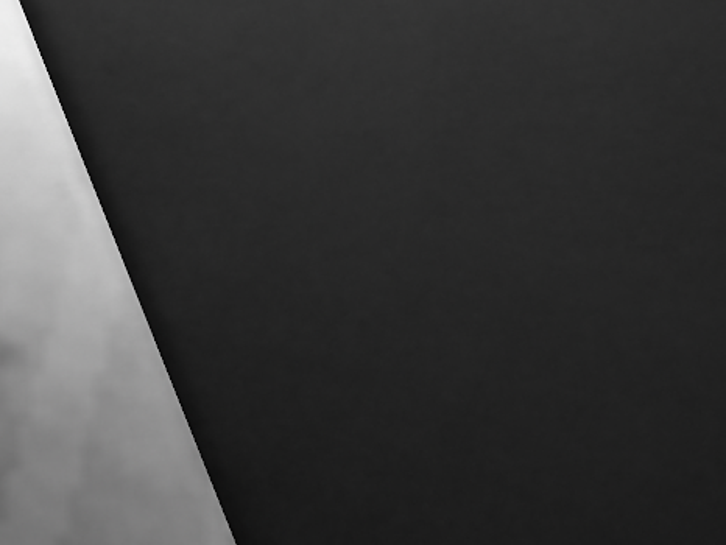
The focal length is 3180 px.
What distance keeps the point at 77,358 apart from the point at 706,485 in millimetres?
125

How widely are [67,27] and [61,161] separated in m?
0.065

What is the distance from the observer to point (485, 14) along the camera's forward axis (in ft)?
2.353

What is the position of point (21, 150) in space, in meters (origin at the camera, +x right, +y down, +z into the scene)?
(-0.073, -0.026, 0.676)

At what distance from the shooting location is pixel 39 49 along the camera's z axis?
0.720 meters

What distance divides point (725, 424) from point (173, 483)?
4.06 inches

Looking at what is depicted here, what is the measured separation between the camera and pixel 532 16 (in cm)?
71.5

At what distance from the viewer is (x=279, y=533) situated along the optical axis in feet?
1.900

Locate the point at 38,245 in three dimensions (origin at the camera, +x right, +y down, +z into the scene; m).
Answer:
(-0.066, -0.006, 0.647)

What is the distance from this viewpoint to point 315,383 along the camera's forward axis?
24.16 inches

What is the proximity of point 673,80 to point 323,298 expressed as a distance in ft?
0.340

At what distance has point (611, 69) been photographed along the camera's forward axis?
0.695 meters

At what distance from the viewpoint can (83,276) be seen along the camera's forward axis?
25.09 inches

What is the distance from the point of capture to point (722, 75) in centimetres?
68.9

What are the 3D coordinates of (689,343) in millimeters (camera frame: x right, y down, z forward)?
(63, 14, 615)

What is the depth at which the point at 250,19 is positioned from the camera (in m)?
0.723

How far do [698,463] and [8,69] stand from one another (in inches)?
7.83

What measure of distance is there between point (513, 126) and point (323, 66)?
0.165 feet
